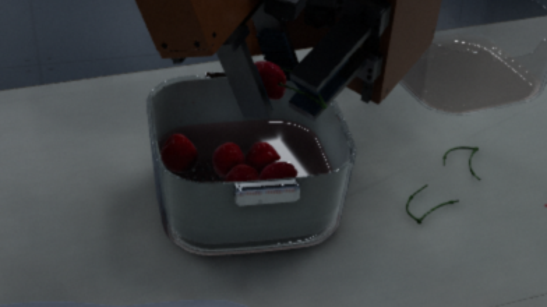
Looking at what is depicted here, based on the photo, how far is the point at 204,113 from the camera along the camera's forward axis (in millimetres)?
814

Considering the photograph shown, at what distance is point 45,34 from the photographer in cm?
259.4

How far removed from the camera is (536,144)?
0.877 m

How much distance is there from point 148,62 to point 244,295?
1.860 metres

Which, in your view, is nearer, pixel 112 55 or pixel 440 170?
pixel 440 170

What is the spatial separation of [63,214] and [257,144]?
16.5cm

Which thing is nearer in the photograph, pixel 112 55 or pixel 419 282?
pixel 419 282

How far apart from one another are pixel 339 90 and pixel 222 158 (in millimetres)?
122

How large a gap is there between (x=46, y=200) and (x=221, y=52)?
215 mm

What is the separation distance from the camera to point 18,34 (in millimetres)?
2587

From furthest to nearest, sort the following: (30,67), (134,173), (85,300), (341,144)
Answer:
(30,67)
(134,173)
(341,144)
(85,300)

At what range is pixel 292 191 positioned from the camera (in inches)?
26.92

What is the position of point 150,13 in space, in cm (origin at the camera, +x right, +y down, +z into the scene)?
(-8.2, -9.3, 62.6)

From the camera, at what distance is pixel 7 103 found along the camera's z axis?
34.90 inches

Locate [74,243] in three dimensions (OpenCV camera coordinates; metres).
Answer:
(-0.152, 0.069, 0.734)

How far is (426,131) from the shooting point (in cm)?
88.5

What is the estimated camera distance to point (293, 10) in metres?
0.662
